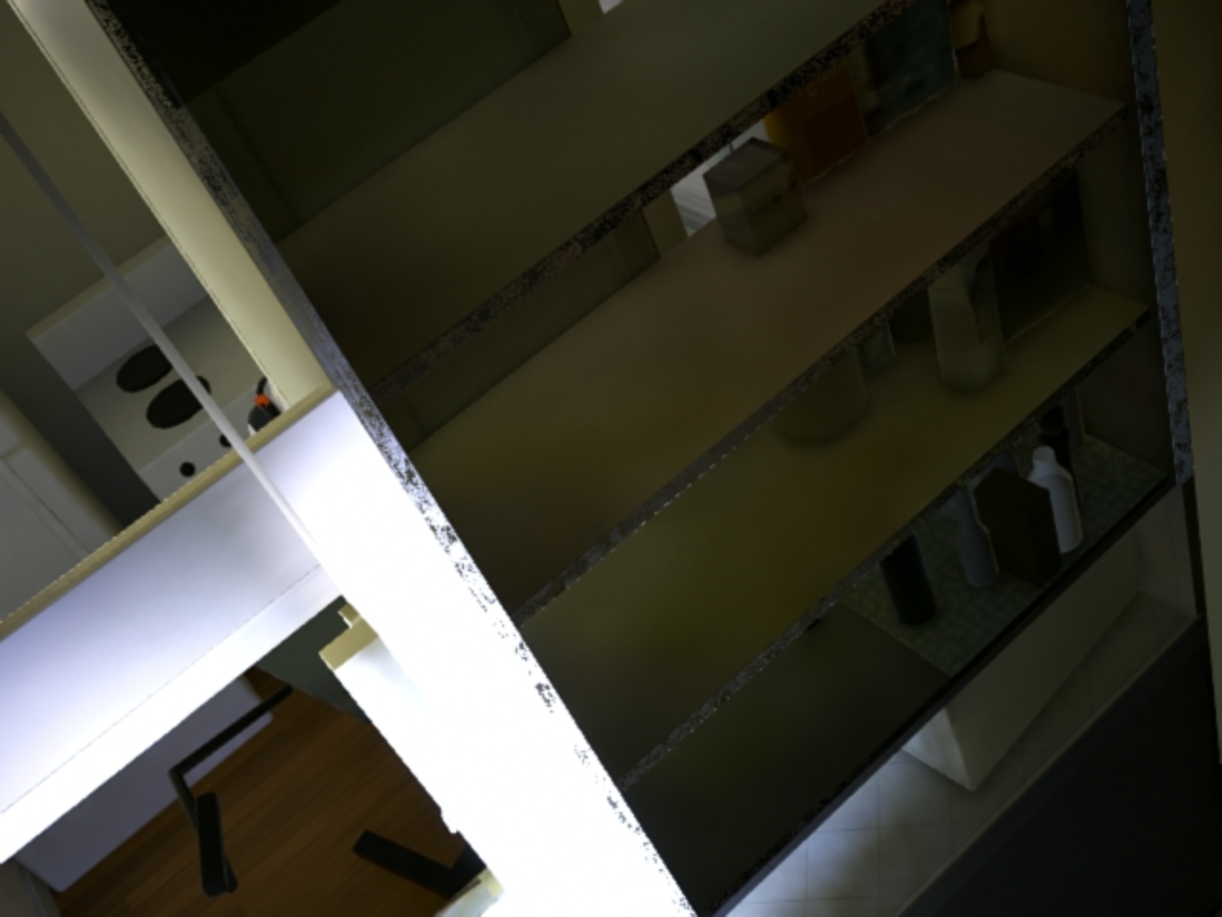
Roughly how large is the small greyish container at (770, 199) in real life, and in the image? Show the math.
Physical span ≈ 11.6 cm
Edge pixels: (739, 145), (774, 246)
Span in the image = √((774 - 739)² + (246 - 145)²) = 107 px
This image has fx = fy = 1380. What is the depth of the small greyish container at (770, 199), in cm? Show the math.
Distance = focal length · physical span / span in the image = 1380 · 11.6 / 107 = 149.6 cm
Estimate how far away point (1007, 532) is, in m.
1.772
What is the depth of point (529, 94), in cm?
133.7
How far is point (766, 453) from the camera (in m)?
1.722
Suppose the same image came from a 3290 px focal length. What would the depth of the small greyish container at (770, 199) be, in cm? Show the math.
Distance = focal length · physical span / span in the image = 3290 · 11.6 / 107 = 356.7 cm
